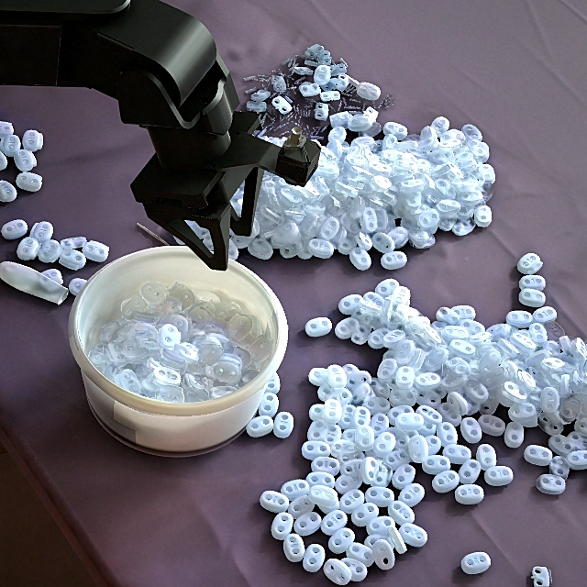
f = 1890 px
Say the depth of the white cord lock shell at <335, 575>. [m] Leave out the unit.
1.40
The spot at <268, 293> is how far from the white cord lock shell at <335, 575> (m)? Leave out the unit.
0.23
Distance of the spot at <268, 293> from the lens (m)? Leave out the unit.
1.49
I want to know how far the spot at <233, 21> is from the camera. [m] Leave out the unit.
1.81
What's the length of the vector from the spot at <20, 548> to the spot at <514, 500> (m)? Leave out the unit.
0.70
